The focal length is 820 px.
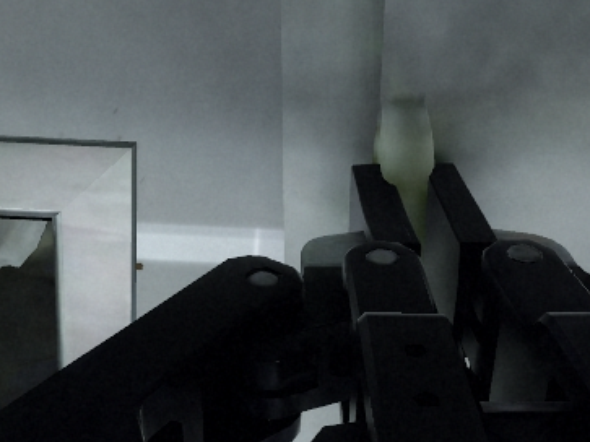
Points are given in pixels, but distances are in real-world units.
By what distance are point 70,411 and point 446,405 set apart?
0.041m

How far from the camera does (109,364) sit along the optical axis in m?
0.099

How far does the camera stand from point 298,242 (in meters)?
0.185

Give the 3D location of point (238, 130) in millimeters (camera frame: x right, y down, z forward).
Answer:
(-12, -19, 175)

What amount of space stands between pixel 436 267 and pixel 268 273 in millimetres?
43

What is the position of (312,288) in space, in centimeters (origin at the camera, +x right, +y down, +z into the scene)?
(0.3, 1.0, 12.8)

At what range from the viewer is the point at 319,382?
123mm

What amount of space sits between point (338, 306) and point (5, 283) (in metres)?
0.312

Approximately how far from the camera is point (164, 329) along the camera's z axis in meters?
0.107

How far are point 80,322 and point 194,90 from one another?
6.2 centimetres

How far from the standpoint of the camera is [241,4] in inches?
6.46

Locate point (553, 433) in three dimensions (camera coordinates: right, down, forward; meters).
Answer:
(0.029, 0.024, 0.095)

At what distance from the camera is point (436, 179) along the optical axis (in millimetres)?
158

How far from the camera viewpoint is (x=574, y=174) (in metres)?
0.175

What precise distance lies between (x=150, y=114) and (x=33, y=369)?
28.5 cm

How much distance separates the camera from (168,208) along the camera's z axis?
18.1cm

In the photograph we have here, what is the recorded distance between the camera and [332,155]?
0.575 feet
